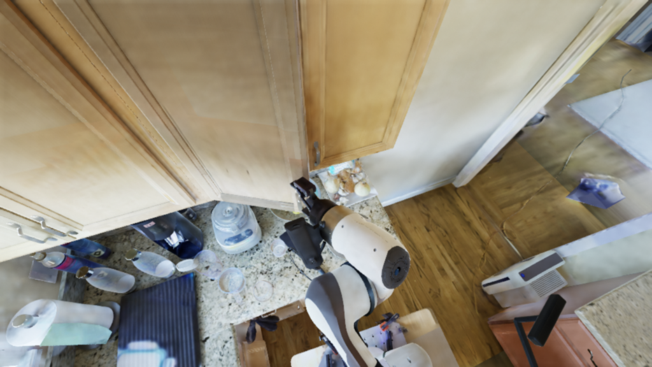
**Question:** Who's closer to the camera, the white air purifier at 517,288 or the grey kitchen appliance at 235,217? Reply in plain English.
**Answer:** The grey kitchen appliance is in front.

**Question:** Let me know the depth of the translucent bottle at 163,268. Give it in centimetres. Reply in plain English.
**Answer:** It's 109.7 cm away.

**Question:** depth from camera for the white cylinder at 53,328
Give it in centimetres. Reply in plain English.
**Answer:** Looks like 80.8 cm.

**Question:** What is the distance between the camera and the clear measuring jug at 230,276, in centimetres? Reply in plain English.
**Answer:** The camera is 115.5 cm from the clear measuring jug at 230,276.

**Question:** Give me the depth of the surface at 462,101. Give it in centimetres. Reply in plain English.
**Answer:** It's 147.1 cm away.

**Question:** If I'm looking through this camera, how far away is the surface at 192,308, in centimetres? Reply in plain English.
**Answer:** I'd say 108.9 cm.

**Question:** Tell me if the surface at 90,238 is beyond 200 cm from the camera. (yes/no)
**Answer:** no

